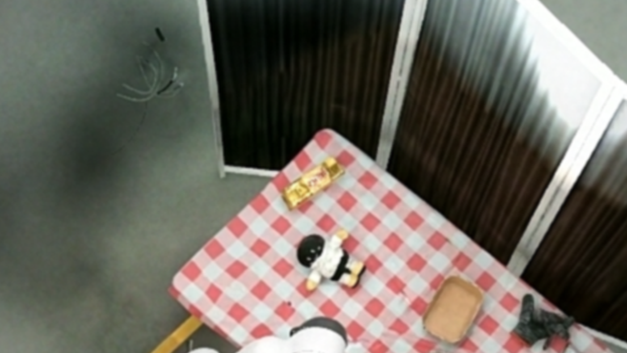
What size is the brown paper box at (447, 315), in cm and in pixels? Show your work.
True span: about 16.3 cm
Endpoints: (436, 336), (468, 280)
Span in the image = sqrt((468 - 436)^2 + (336 - 280)^2) = 64 px
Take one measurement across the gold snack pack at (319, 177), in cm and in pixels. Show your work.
True span: about 17.1 cm
Endpoints: (284, 202), (339, 164)
Span in the image = sqrt((339 - 284)^2 + (202 - 164)^2) = 67 px
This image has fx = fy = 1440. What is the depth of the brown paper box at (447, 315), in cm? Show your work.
Distance from the camera = focal length * true span / span in the image = 1440 * 16.3 / 64 = 366.8 cm
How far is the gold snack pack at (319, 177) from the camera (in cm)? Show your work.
Distance from the camera = focal length * true span / span in the image = 1440 * 17.1 / 67 = 367.5 cm
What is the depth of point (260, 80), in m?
3.718
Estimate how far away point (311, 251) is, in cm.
360.0
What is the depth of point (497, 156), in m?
3.510
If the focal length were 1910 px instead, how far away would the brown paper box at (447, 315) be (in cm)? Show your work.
Distance from the camera = focal length * true span / span in the image = 1910 * 16.3 / 64 = 486.5 cm
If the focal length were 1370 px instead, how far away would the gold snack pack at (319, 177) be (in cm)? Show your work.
Distance from the camera = focal length * true span / span in the image = 1370 * 17.1 / 67 = 349.7 cm
